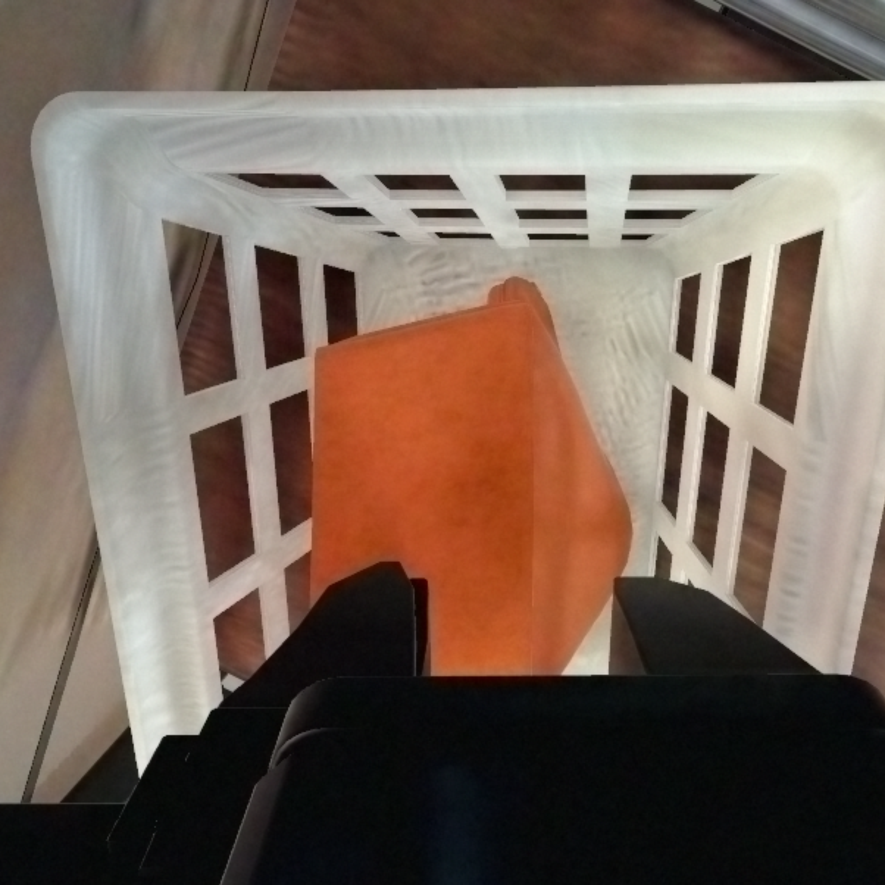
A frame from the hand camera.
how to center the jaws on the white basket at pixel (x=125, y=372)? left or right, up or down, how much
I need it in inches. Number only. Use signs: + is right and down. [-2.1, -1.2]
what's the forward distance to pixel (x=775, y=224) from the fingertips along the approach axis
I need it in inches. Number only. 0.7
Looking at the fingertips, which is closer: pixel (x=390, y=243) or pixel (x=502, y=419)? pixel (x=502, y=419)
Please say whether pixel (x=775, y=224) lies to the right of the robot's hand. Yes.
Report the distance the white basket lies ahead of the fingertips along the gripper's heading. I need it in inches. Number only. 0.5
Self-check: in my camera frame, up or down to aim at pixel (x=775, y=224)? up
